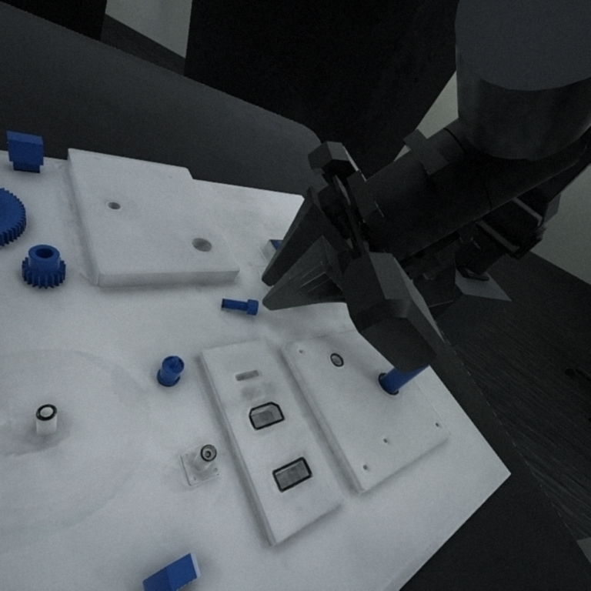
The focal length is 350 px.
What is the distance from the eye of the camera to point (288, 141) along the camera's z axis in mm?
616

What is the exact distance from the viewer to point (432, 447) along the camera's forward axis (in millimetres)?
273

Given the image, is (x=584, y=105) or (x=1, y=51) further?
(x=1, y=51)

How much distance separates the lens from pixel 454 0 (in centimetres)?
147.7

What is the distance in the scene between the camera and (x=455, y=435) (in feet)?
0.96

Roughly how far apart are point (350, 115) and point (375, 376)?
1748 mm

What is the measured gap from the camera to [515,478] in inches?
11.84

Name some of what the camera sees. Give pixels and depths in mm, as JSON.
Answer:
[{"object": "small blue fastener", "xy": [252, 310], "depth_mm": 270}, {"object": "small blue block", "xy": [183, 566], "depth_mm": 135}, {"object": "small blue gear", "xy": [38, 265], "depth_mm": 205}, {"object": "small blue cylinder", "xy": [175, 364], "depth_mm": 201}]

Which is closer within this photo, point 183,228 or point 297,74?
point 183,228

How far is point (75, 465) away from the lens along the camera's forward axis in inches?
6.39

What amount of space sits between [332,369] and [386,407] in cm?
5.1

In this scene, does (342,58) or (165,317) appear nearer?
(165,317)

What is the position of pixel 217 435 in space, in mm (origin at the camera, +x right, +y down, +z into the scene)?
(-46, 82, 202)

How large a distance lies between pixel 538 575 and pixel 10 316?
0.39 m

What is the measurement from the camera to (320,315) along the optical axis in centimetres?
32.0

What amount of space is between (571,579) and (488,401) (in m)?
1.62

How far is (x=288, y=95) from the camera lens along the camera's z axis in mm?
1633

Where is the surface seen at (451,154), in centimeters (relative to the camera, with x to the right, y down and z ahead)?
(8.3, -7.6, 18.5)
